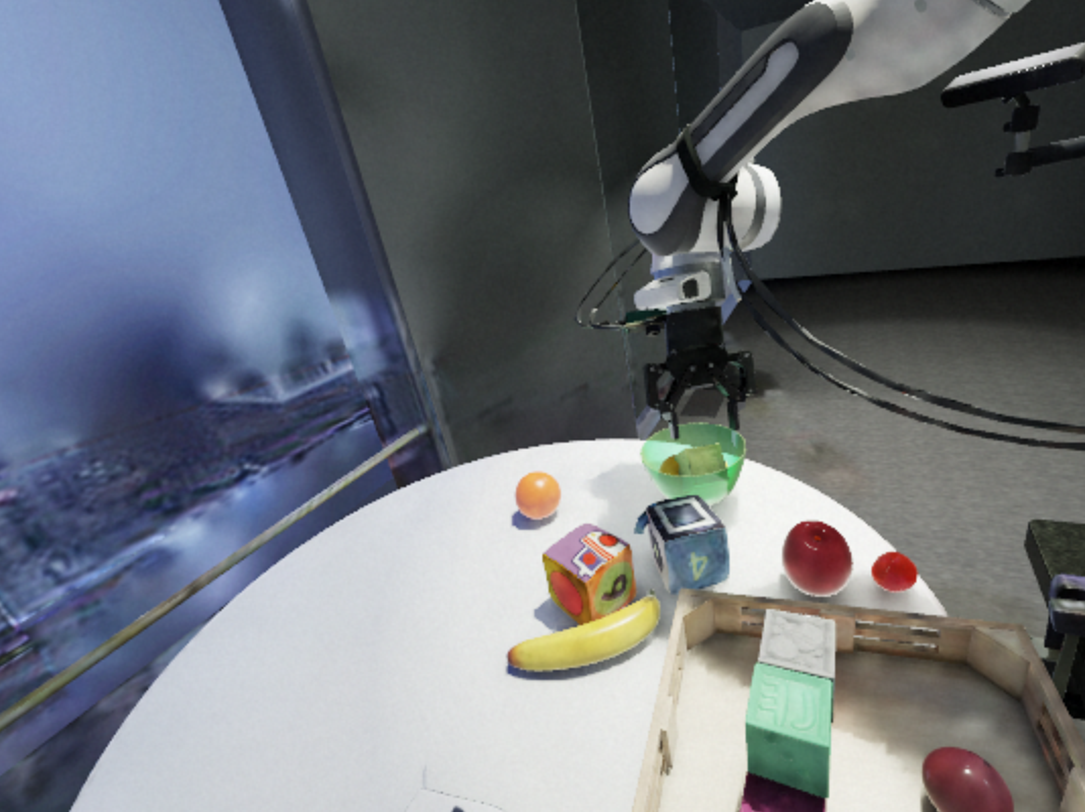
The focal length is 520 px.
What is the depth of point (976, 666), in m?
0.471
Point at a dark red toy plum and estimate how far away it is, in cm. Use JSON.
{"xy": [990, 802], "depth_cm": 34.9}
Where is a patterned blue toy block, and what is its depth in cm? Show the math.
Pixel: (687, 543)
Opposite edges: (662, 499), (710, 584)
Span in the image = √((710 − 662)² + (584 − 499)²) = 98 px
Actual span ≈ 11.3 cm
Depth = focal length × actual span ÷ span in the image = 520 × 11.3 ÷ 98 = 60.0 cm
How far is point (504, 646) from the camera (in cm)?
59.3
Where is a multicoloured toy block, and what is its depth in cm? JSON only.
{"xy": [573, 567], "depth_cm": 57.6}
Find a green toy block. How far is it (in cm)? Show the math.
Pixel: (793, 723)
Opposite edges: (745, 730), (830, 730)
Span in the image = 830 − 745 = 85 px
Actual span ≈ 5.4 cm
Depth = focal length × actual span ÷ span in the image = 520 × 5.4 ÷ 85 = 33.0 cm
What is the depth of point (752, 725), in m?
0.357
